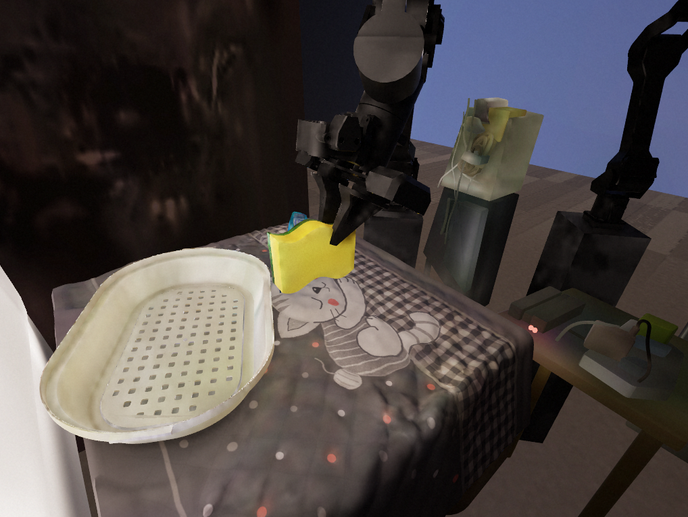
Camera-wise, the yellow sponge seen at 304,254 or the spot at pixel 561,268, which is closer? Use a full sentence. Of the yellow sponge seen at 304,254 and the spot at pixel 561,268, the one in front from the camera's view is the yellow sponge seen at 304,254.
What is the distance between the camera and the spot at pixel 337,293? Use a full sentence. The camera sees the spot at pixel 337,293 at a depth of 53.9 cm.
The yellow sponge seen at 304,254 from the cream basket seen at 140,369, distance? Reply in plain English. Straight-line distance, the yellow sponge seen at 304,254 to the cream basket seen at 140,369: 22.7 cm.
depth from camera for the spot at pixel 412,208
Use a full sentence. Looking through the camera, the spot at pixel 412,208 is about 33.4 cm away.
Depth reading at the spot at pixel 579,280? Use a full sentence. From where the picture was taken, the spot at pixel 579,280 is about 87.3 cm away.
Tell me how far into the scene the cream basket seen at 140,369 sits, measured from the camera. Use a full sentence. The distance from the camera to the cream basket seen at 140,369 is 38.1 cm.
